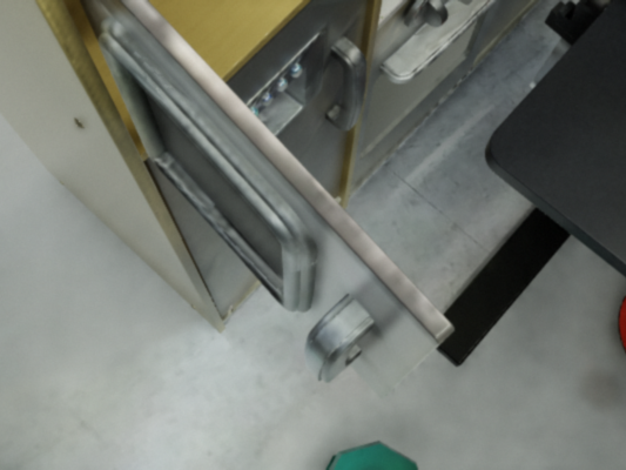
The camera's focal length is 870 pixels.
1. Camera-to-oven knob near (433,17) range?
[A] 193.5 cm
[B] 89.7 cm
B
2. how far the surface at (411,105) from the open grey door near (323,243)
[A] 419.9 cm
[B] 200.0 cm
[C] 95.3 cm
C
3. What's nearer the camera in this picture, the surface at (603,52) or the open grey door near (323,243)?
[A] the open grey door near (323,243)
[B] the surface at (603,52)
A
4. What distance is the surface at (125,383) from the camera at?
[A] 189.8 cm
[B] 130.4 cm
B
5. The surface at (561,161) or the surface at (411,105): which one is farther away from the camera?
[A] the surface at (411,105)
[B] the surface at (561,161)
A
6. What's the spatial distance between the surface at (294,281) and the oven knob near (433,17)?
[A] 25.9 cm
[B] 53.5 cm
B
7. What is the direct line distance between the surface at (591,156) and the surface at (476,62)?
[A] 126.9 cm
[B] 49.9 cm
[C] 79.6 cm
C
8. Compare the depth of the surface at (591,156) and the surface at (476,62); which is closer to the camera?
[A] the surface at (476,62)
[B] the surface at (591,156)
B
